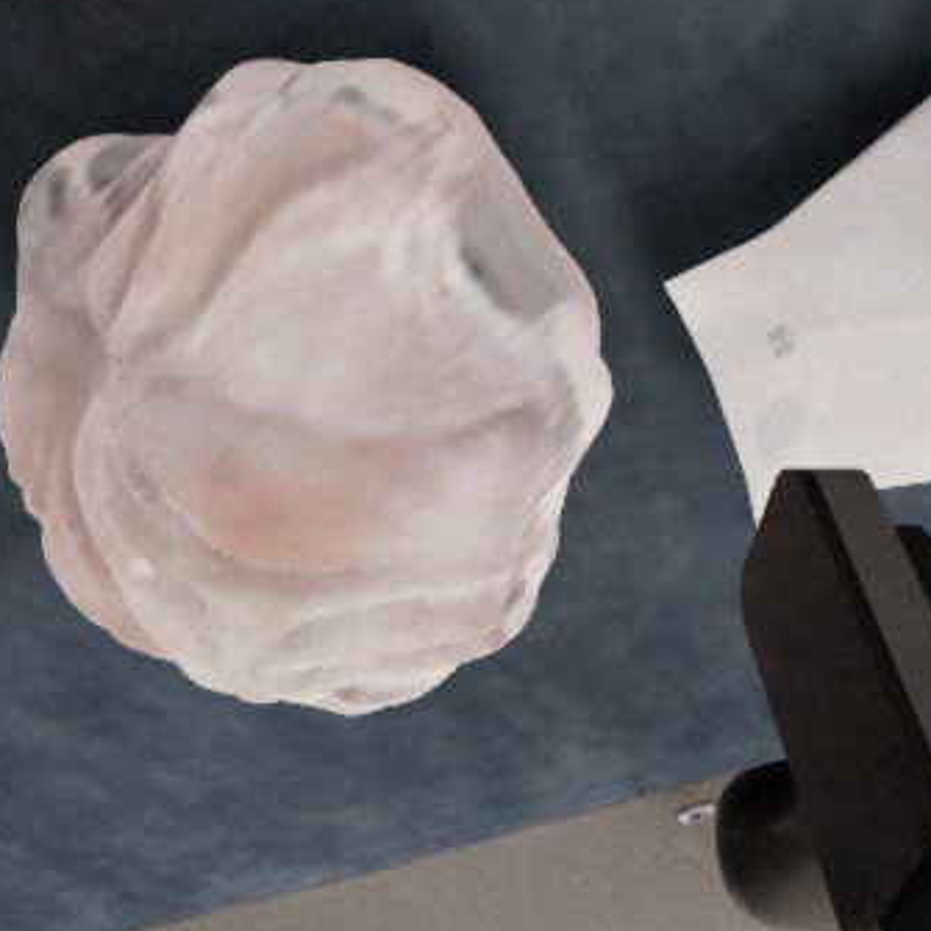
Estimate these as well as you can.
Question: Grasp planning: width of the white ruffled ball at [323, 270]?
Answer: 9.7 centimeters

